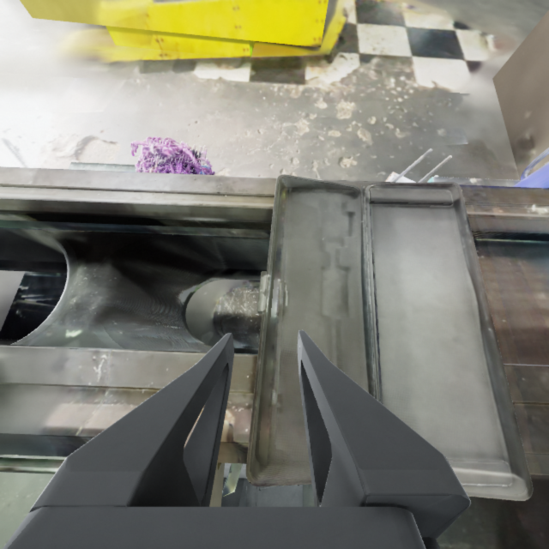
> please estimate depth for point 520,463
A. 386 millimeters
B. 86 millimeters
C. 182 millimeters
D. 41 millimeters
C
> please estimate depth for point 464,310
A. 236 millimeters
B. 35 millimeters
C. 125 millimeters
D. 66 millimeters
A
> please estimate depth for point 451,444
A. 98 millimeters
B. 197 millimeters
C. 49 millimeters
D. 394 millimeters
B
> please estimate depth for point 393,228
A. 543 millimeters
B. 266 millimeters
B
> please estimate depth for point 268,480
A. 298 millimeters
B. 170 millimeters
B
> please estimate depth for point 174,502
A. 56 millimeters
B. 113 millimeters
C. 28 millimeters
A
